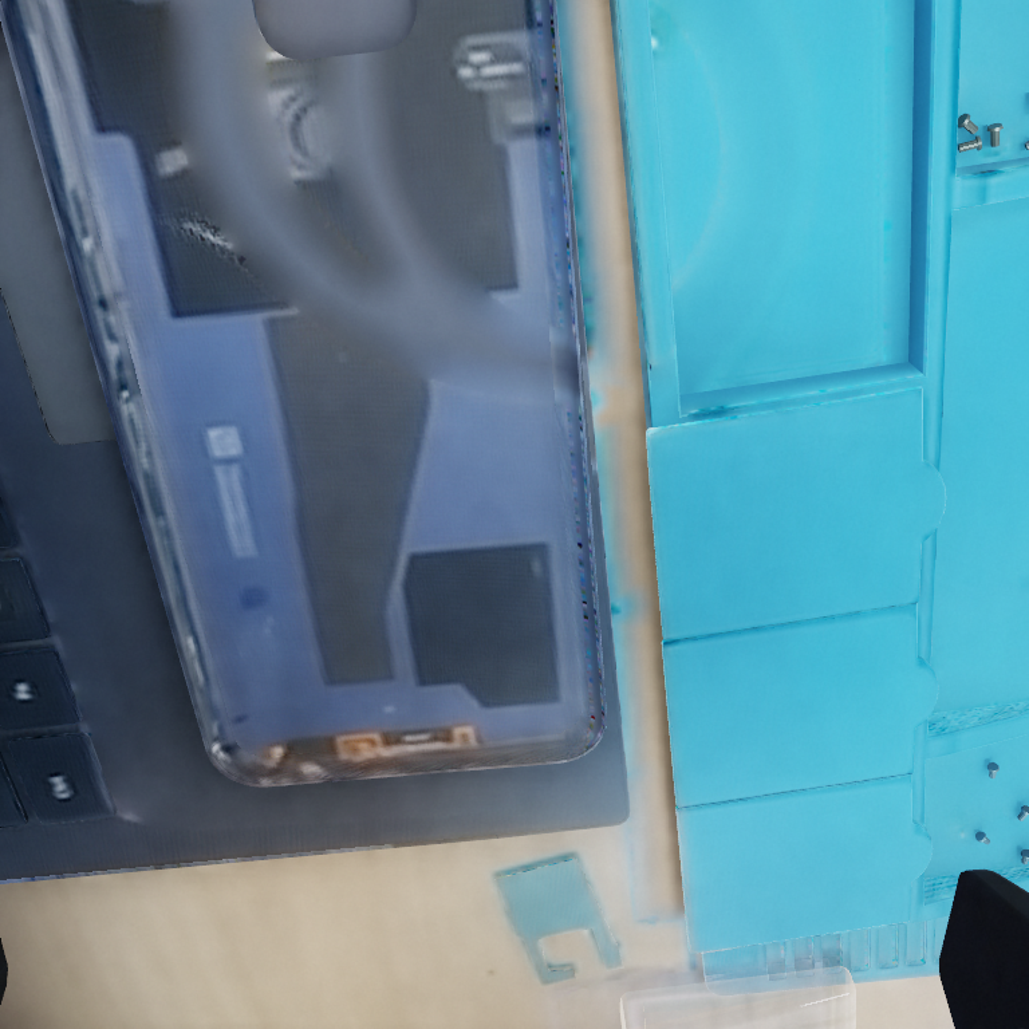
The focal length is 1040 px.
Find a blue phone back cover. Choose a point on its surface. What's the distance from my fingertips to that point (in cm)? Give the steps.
Where the fingertips would meet: at (477, 919), depth ~ 10.5 cm
Blue phone back cover: at (422, 359), depth ~ 16.8 cm
Forward = object depth - fingertip depth = 16.8 - 10.5 = 6.3 cm
Right of the fingertips ~ -1.1 cm
Down from the fingertips ~ -6.6 cm
Total distance = sqrt(forward**2 + right**2 + down**2) = sqrt(6.3**2 + (-1.1)**2 + (-6.6)**2) = 9.2 cm
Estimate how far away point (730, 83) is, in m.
0.17
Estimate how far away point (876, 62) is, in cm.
16.3
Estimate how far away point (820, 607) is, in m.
0.19
